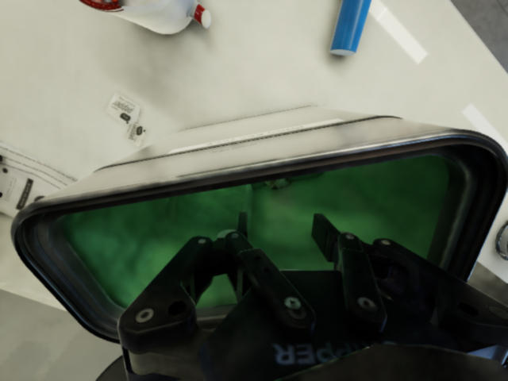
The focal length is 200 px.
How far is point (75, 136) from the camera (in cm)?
28.8
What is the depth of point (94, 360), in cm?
28.0
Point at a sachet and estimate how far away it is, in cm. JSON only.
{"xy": [118, 106], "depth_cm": 26.8}
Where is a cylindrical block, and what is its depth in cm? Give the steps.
Location: (350, 32)
Edges: (336, 23), (362, 29)
Apparent size = √((362 - 336)² + (29 - 23)²) = 27 px
True size ≈ 2.8 cm
Depth = focal length · true size / apparent size = 200 · 2.8 / 27 = 20.7 cm
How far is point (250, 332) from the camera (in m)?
0.06
